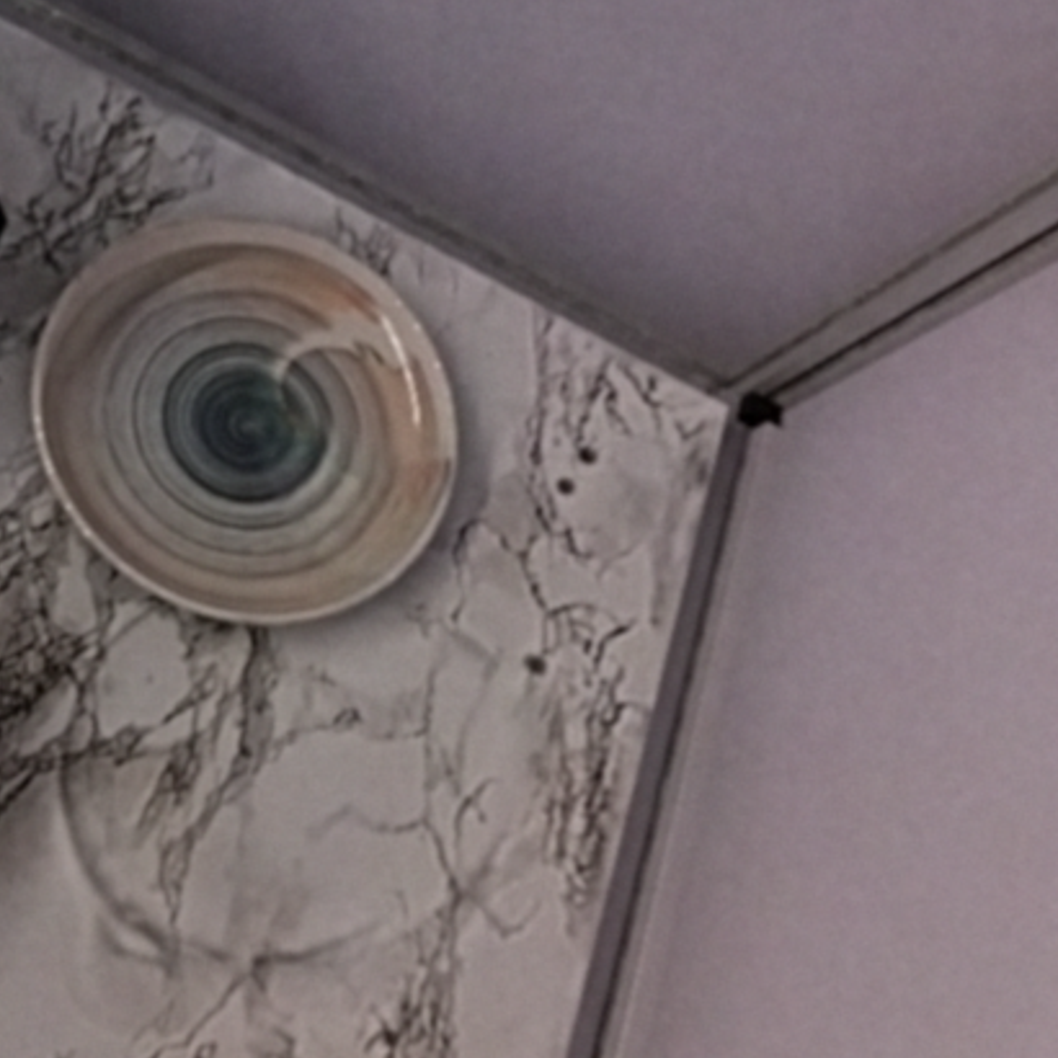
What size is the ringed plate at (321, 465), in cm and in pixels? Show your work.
Real size ≈ 19.4 cm
Edges: (34, 419), (456, 419)
Size in pixels = 456 - 34 = 422 px
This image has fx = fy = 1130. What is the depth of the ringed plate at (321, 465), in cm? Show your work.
Distance from the camera = focal length × real size / size in pixels = 1130 × 19.4 / 422 = 51.9 cm
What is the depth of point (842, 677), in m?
0.519
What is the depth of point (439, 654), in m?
0.539
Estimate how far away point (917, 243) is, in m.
0.560
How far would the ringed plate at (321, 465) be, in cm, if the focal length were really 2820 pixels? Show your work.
Distance from the camera = focal length × real size / size in pixels = 2820 × 19.4 / 422 = 129.6 cm
